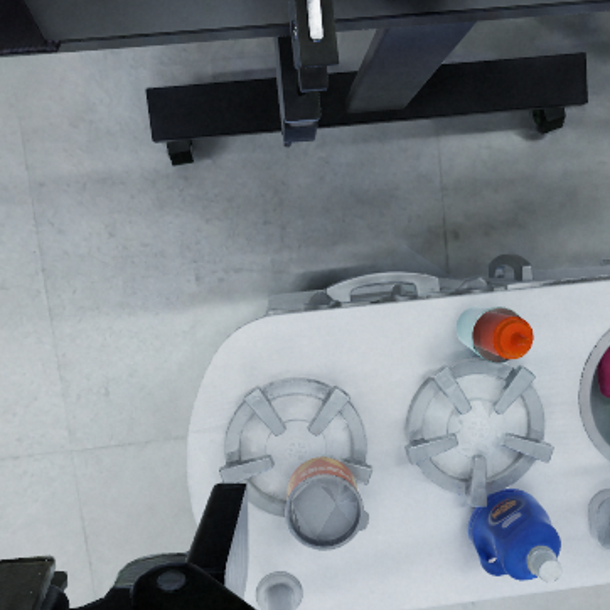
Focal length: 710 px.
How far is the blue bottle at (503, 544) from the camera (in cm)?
64.3
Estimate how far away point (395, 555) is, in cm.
69.0
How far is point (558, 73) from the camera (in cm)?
99.0
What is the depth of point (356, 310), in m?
0.652
